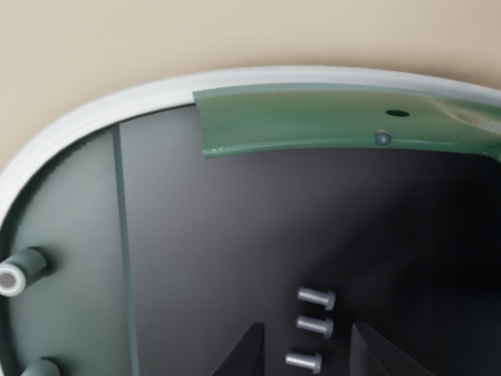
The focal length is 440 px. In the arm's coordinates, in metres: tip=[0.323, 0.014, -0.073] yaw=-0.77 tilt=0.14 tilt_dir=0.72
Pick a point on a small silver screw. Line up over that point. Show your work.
Small silver screw: at (329, 298)
Going straight down, the gripper lands at: (302, 307)
Error right in the picture: about 0.007 m
Error up in the picture: about 0.006 m
Picture right, in the arm's axes = (cos(yaw), sin(yaw)) = (cos(-0.77), sin(-0.77)) = (0.718, -0.696)
Picture up, in the arm's axes = (-sin(yaw), cos(yaw)) = (0.696, 0.718)
Move = error right * picture right + error up * picture up = 0.007 * (0.718, -0.696) + 0.006 * (0.696, 0.718) = (0.009, -0.001) m
New position = tip + move = (0.323, 0.014) + (0.009, -0.001) = (0.332, 0.013) m
Distance to move = sqrt(0.009^2 + (-0.001)^2) = 0.009 m
Lined up already (within 0.02 m)? 0.009 < 0.02, so yes
